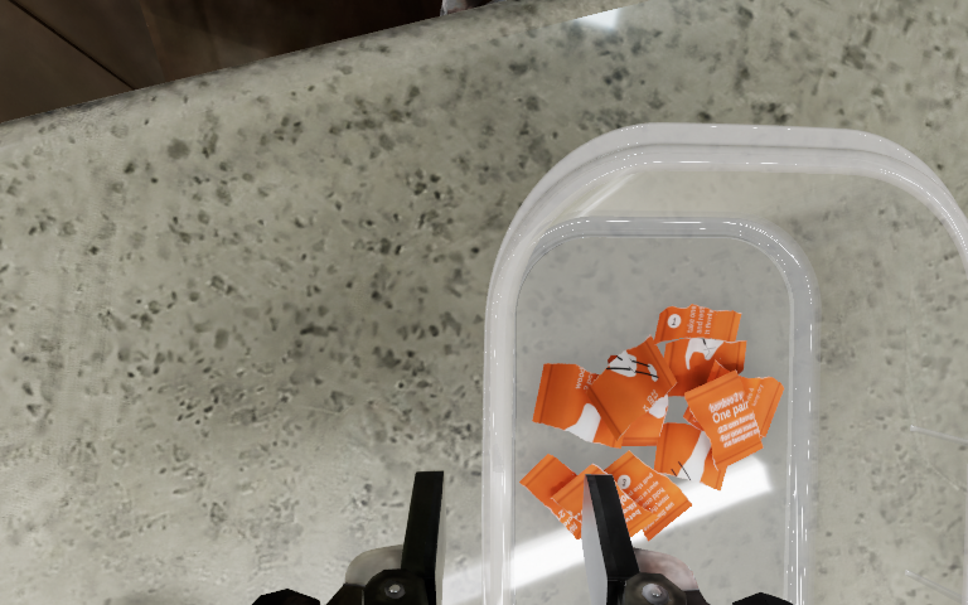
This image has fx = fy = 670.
Query: Depth reading at the orange packet at <725, 397>?
A) 8.1 inches B) 4.2 inches
Result: A)
Query: how wide the orange packet at <725, 397> is?
Result: 0.6 inches
